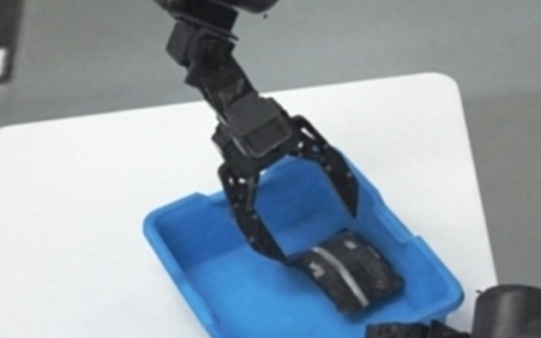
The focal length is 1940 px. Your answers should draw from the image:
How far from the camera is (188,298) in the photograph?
1.988m

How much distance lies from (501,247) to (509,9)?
71.3 centimetres

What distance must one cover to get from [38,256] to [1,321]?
0.351 feet

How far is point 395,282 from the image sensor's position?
6.669 feet

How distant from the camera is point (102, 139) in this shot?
92.57 inches

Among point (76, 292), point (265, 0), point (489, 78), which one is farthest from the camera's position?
point (489, 78)

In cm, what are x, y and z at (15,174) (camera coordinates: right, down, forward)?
(-30.5, 0.7, 232.1)

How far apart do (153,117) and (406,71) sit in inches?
54.44

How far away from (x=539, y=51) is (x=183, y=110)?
4.758 feet

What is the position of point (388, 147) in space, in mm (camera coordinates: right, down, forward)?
(137, -24, 2254)

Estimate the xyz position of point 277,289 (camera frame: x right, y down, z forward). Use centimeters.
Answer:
(0.7, 12.9, 208.1)

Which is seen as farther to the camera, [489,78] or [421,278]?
[489,78]

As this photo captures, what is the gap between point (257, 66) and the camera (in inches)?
148.61

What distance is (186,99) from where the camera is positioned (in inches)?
146.58

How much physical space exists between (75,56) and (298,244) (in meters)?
1.839

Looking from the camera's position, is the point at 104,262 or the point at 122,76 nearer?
the point at 104,262

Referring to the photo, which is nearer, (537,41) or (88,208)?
(88,208)

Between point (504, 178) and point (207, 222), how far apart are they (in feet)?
4.466

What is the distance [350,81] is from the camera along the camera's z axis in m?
3.691

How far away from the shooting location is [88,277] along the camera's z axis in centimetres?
214.8

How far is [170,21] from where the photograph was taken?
394.8 cm

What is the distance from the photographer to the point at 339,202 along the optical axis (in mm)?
2137

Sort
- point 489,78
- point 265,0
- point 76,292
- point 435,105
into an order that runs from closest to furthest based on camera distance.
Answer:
point 265,0 < point 76,292 < point 435,105 < point 489,78
